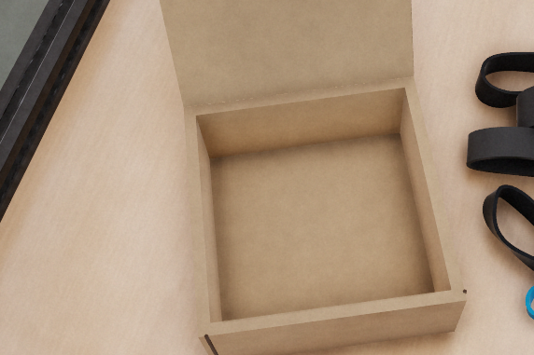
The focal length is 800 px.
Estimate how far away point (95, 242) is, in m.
0.370
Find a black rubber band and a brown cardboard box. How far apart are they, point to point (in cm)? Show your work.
Black rubber band: at (532, 160), depth ≈ 38.2 cm
Brown cardboard box: at (286, 234), depth ≈ 36.6 cm
Difference across the image ≈ 12.2 cm
Depth difference = 38.2 − 36.6 = 1.6 cm
Total distance = √(difference across the image² + depth difference²) = √(12.2² + 1.6²) = 12.3 cm
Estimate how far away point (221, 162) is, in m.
0.383
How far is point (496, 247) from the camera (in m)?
0.366
